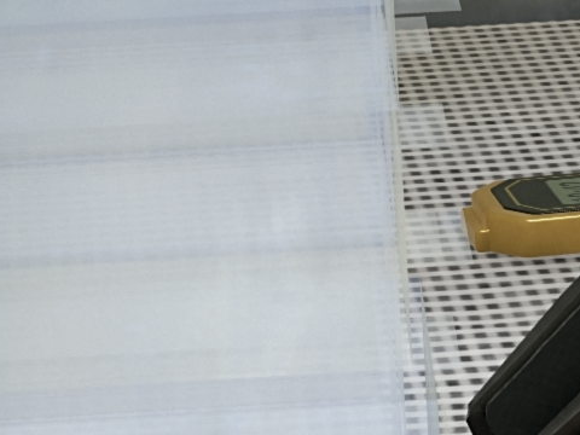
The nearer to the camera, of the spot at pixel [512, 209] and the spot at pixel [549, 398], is the spot at pixel [549, 398].
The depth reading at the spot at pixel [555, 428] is 48.4 cm.
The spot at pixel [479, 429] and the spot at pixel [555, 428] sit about 3.4 cm from each other.
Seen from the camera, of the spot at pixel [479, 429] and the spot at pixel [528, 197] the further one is the spot at pixel [528, 197].
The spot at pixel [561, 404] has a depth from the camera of 51.7 cm.
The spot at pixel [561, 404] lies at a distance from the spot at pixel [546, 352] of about 0.7 cm.
